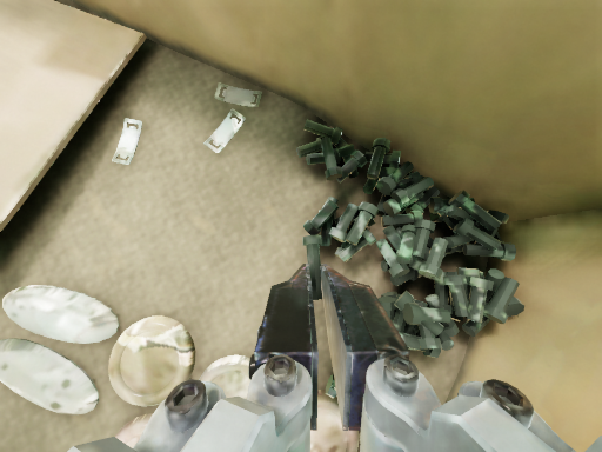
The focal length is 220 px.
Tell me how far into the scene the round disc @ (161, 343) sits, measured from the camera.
Approx. 11.7 centimetres
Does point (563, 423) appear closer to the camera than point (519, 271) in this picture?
Yes
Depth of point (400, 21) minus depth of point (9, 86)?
Approx. -5.7 centimetres
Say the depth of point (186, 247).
Approx. 12.8 centimetres
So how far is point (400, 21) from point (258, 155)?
Approx. 9.1 centimetres
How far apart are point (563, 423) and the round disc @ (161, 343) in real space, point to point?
Approx. 17.1 centimetres
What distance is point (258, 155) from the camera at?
Approx. 13.6 centimetres
